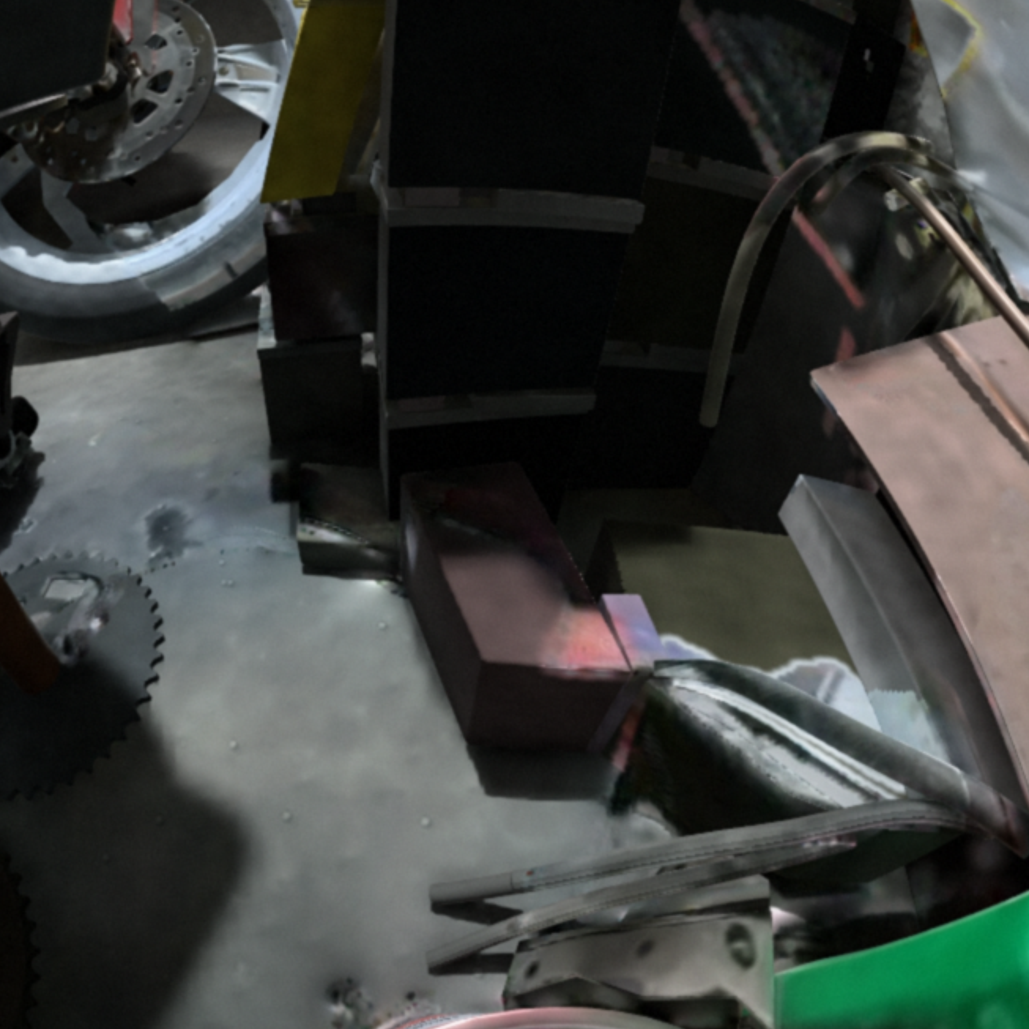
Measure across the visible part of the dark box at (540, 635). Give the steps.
Actual span ≈ 14.2 cm
Edges: (473, 466), (588, 753)
Span in pixels = sqrt((588 - 473)^2 + (753 - 466)^2) = 309 px
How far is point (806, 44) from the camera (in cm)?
17.7
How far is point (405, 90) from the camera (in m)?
0.165
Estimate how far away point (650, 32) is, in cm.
15.8
